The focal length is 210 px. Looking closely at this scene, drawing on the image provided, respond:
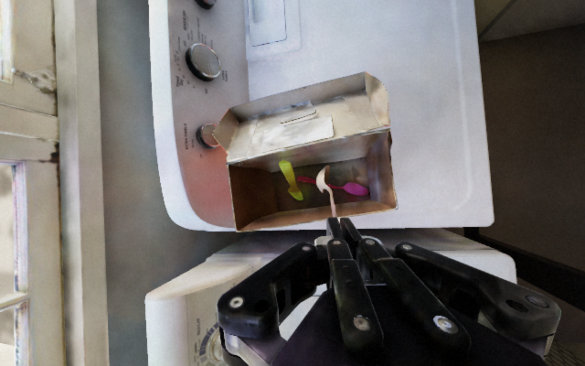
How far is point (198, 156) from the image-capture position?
0.430 meters

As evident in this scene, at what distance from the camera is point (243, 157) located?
0.311 m

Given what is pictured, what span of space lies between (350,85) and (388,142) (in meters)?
0.123

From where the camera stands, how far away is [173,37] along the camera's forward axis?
0.409 metres

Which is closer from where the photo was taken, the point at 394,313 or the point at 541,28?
the point at 394,313

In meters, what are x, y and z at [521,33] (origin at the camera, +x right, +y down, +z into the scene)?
(1.255, -0.819, 1.170)

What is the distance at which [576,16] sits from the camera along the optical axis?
3.520ft

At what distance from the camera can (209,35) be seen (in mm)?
468

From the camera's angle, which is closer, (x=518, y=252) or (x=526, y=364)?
(x=526, y=364)

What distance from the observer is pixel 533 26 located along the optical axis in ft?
3.669

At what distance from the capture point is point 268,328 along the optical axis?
75 mm

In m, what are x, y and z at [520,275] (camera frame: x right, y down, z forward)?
(0.851, 0.346, 0.797)

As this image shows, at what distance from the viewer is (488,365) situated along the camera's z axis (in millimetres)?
60

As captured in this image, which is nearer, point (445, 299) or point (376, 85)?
point (445, 299)

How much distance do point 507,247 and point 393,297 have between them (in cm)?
116.3

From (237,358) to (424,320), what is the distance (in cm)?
6.7

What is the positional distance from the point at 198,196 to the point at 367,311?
1.345 feet
